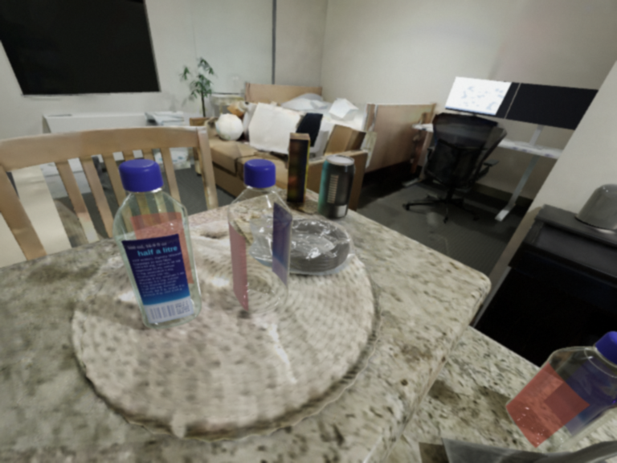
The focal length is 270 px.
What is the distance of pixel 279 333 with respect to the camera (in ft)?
0.997

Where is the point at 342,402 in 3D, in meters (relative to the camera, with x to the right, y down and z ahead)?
(0.032, 0.162, 0.251)

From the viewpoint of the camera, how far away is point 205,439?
0.215 meters

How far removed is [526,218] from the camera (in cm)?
133.2

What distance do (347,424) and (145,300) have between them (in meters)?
0.223

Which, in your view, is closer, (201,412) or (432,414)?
(201,412)

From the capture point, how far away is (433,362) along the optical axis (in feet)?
0.978

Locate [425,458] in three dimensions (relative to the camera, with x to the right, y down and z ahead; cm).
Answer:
(13.9, 27.1, 31.6)

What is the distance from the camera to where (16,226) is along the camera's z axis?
560 millimetres

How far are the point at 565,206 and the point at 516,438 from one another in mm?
1317

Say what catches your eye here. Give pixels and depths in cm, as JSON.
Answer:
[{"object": "black can", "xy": [339, 195], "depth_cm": 52.2}, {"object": "clear water bottle", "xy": [258, 275], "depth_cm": 28.6}, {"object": "bar stool", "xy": [76, 143], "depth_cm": 60.7}]

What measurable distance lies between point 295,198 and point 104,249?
1.190 feet

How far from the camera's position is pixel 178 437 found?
0.214 metres

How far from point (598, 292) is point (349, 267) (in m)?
1.052

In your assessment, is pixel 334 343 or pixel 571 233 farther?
pixel 571 233

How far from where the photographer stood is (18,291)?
0.328m

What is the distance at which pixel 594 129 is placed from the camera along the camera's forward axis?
1082 mm
